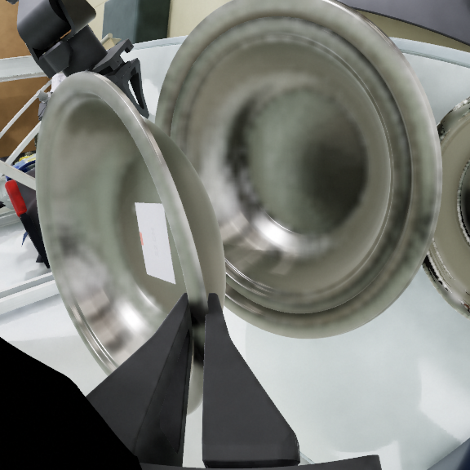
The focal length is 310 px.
How far forward of the tool tip is the steel bowl @ (237, 12), along the tool axis? Use millimeters. Tell me briefly.
=> Along the tool axis, the steel bowl @ (237, 12) sits beyond the tool tip by 142 millimeters.
Is the steel bowl @ (237, 12) left or right of the gripper, and by how much? Use millimeters. Tell me briefly.
=> Measured sideways from the fingers, the position of the steel bowl @ (237, 12) is 16 millimeters right.
